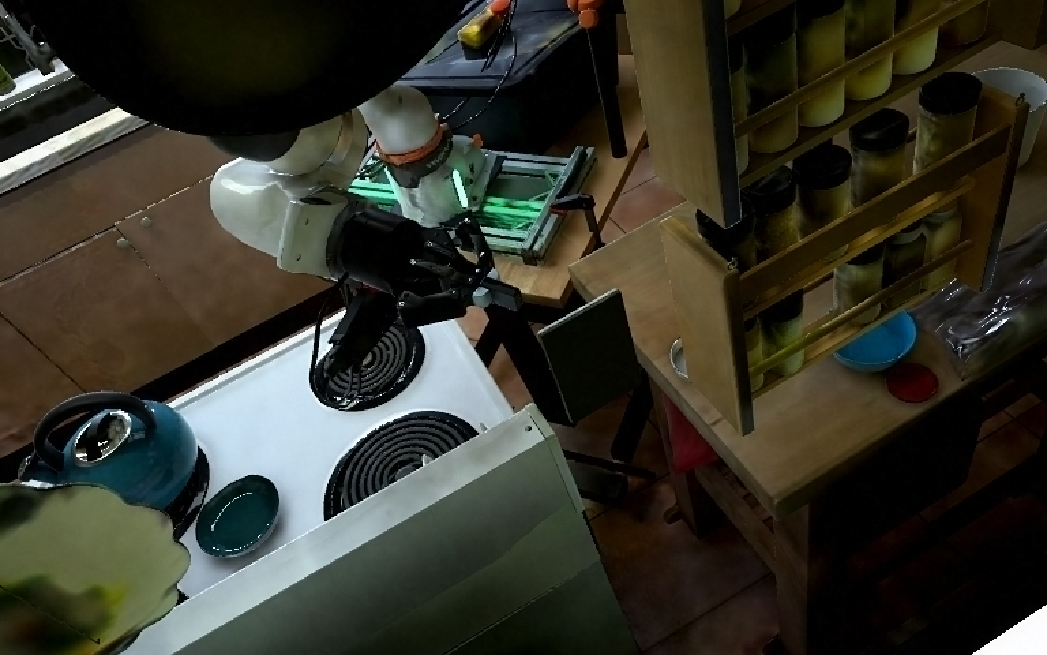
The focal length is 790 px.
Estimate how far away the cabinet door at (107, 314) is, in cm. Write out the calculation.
Actual size ~ 41.0 cm
Edge pixels: (53, 360), (155, 275)
Apparent size = sqrt((155 - 53)**2 + (360 - 275)**2) = 133 px
Distance = focal length * actual size / apparent size = 790 * 41.0 / 133 = 243.5 cm
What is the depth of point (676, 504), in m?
1.930
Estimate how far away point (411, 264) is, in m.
0.724
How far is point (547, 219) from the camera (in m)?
1.424
